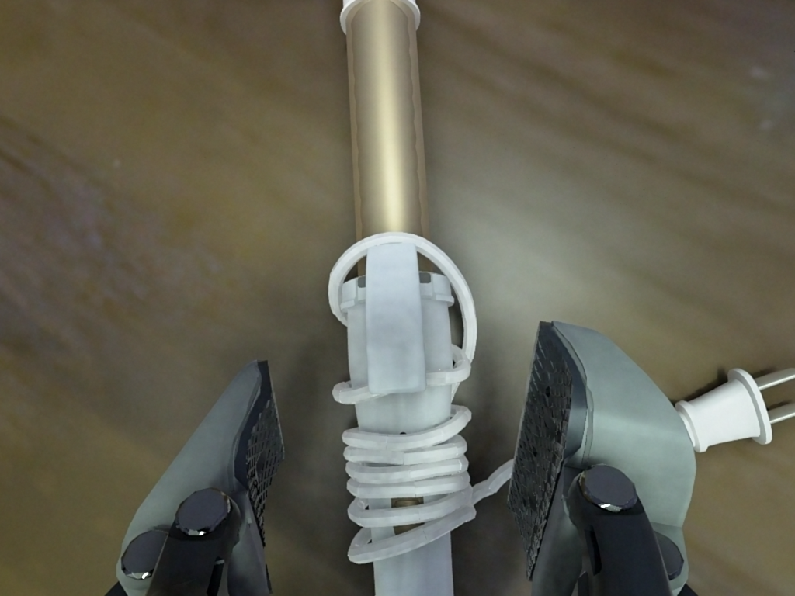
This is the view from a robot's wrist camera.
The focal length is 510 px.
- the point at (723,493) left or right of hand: right
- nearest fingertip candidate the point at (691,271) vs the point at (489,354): point at (489,354)
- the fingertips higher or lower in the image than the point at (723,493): higher
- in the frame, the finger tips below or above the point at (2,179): below
